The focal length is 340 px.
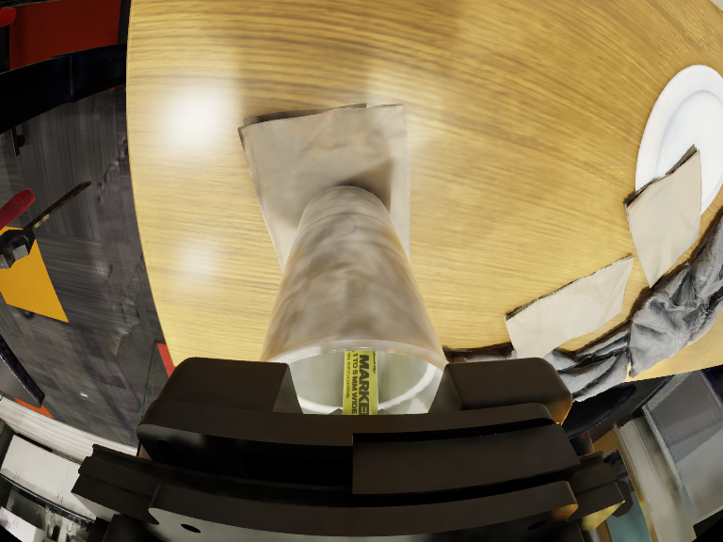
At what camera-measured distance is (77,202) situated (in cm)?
98.0

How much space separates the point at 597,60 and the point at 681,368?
772 mm

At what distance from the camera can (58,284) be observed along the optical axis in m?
1.212

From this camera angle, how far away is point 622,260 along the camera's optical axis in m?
0.282

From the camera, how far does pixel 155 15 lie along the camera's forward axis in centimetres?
13.9

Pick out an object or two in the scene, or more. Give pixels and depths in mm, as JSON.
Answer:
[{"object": "brown napkin", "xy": [659, 211], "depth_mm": 238}, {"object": "gray cloth", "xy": [647, 342], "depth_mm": 325}]

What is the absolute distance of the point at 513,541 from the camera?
3.0 centimetres

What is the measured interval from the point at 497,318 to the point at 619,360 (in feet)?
0.739

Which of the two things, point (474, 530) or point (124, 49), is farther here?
point (124, 49)

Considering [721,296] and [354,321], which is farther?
[721,296]

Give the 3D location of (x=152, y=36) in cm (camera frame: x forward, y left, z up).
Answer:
(14.7, 13.3, 14.9)

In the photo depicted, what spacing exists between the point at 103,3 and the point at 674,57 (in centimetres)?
130.9

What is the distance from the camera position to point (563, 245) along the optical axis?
27.0cm

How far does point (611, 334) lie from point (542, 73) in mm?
351

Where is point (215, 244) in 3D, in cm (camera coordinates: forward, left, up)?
(25.0, 11.6, 2.1)

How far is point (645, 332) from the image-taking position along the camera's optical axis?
325 millimetres

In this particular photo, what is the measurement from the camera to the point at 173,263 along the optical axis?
0.258m

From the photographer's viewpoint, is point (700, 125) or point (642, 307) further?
point (642, 307)
